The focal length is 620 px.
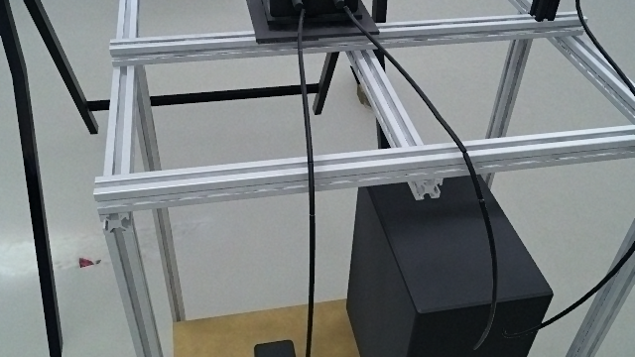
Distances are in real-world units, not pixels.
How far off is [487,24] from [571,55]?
0.345 feet

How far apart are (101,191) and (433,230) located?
1.416 feet

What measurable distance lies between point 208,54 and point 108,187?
0.222m

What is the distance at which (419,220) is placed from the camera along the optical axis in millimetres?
762

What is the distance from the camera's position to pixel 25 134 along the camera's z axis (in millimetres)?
1092

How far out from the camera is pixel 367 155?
47.6 cm

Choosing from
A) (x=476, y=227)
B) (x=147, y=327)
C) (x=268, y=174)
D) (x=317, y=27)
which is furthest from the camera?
(x=476, y=227)

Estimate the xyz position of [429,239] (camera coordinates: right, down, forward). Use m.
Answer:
(0.132, 0.072, 0.738)

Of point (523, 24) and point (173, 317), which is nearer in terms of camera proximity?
point (523, 24)

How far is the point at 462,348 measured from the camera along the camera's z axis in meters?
0.714

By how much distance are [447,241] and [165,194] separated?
39.4 centimetres

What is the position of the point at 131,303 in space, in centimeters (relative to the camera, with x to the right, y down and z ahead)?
(-15.3, 10.3, 51.2)

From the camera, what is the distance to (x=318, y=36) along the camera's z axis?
61.2 centimetres

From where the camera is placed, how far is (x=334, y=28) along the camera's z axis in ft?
2.045

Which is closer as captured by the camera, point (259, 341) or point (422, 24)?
point (422, 24)

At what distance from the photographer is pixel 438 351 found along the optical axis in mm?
707

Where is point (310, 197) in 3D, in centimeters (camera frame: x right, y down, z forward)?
(-0.5, 1.4, 43.9)

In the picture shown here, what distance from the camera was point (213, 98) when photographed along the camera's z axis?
1613 millimetres

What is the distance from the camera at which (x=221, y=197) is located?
0.457 meters

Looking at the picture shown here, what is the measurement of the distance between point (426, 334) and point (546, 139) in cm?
27.7

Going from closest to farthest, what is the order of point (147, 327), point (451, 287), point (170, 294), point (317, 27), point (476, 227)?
point (147, 327) < point (317, 27) < point (451, 287) < point (476, 227) < point (170, 294)

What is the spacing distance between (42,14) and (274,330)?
2.406ft

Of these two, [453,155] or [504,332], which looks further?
[504,332]
